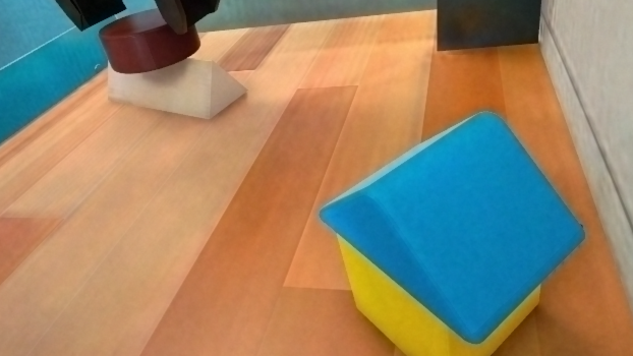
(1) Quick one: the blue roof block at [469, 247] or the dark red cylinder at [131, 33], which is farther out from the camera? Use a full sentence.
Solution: In terms of distance to the camera, between the dark red cylinder at [131, 33] and the blue roof block at [469, 247] the larger belongs to the dark red cylinder.
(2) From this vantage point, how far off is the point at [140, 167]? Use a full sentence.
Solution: The point at [140, 167] sits 179 millimeters from the camera.
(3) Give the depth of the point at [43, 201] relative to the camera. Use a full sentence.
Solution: The z-distance from the camera to the point at [43, 201] is 174 millimeters.
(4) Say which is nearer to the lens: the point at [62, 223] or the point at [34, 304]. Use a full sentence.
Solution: In the comparison between the point at [62, 223] and the point at [34, 304], the closer to the camera is the point at [34, 304].
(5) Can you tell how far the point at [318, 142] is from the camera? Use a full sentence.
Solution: The camera depth at the point at [318, 142] is 165 millimeters.
